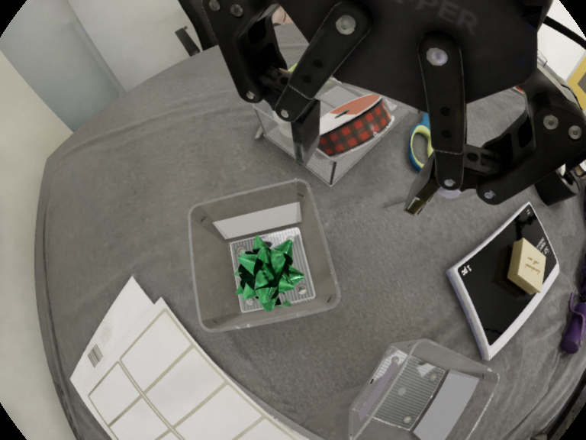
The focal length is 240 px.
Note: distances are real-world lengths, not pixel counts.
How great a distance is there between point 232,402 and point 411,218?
0.887ft

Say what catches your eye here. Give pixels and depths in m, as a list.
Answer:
- tan box (526, 274): 0.166 m
- green bow (275, 270): 0.192 m
- clear bin (455, 384): 0.150 m

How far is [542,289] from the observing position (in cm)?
17.6

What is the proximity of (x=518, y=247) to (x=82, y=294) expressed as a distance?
0.561 m

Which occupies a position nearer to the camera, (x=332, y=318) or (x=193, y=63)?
(x=332, y=318)

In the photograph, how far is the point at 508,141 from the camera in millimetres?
68

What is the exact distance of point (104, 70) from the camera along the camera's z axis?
3.299 feet

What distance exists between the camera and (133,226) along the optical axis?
26.2cm

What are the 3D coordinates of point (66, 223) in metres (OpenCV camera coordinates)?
(-0.389, 0.006, 0.275)

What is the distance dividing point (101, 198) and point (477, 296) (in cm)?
51.2

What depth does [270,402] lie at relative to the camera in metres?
0.183

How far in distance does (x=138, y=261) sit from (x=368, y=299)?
0.264m

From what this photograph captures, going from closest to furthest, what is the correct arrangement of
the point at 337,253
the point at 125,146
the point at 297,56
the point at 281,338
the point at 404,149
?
1. the point at 281,338
2. the point at 337,253
3. the point at 404,149
4. the point at 125,146
5. the point at 297,56

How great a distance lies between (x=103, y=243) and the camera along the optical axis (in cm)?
25.6

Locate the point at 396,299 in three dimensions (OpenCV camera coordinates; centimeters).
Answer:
(10.3, 7.9, 21.3)

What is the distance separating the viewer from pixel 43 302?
0.736 feet

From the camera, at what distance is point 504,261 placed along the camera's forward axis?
7.74 inches

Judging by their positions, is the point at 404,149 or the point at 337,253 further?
the point at 404,149
